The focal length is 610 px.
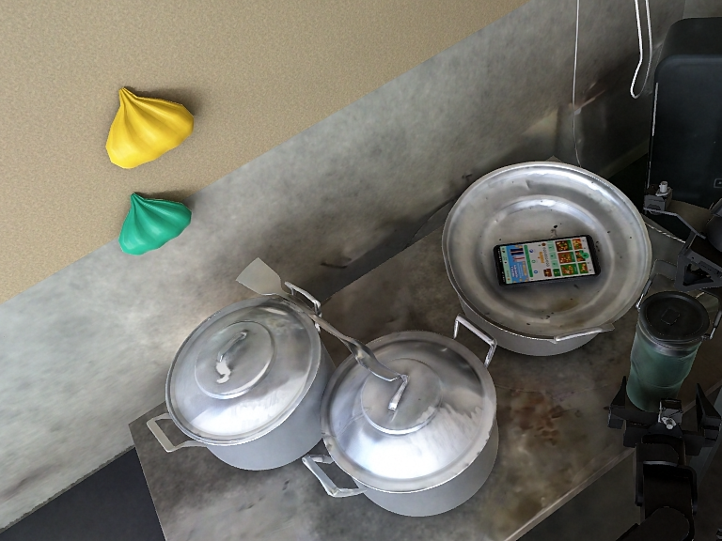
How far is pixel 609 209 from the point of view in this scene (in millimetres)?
1050

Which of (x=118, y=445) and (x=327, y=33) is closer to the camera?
(x=327, y=33)

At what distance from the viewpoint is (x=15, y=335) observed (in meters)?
1.079

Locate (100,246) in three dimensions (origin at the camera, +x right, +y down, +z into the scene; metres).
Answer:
(-0.452, -0.042, 1.060)

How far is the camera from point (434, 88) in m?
1.232

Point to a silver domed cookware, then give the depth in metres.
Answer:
(380,451), 0.873 metres

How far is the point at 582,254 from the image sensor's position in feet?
3.386

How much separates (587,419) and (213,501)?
0.652 metres

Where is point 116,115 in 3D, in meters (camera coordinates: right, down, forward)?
(-0.371, -0.235, 0.925)

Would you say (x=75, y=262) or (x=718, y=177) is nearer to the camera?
(x=75, y=262)

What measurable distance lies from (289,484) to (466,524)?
0.310 m

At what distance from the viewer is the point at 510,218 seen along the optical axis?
109.5cm

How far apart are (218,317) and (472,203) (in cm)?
49.4

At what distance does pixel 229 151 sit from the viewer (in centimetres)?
107.9

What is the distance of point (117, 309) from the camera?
1.157 m

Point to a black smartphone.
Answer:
(562,251)

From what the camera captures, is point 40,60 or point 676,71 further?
point 676,71

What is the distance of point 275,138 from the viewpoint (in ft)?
3.644

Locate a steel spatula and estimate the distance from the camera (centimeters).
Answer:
(267, 285), 109.0 centimeters

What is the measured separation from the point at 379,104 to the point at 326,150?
0.445ft

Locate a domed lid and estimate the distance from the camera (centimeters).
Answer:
(235, 394), 93.4 centimeters
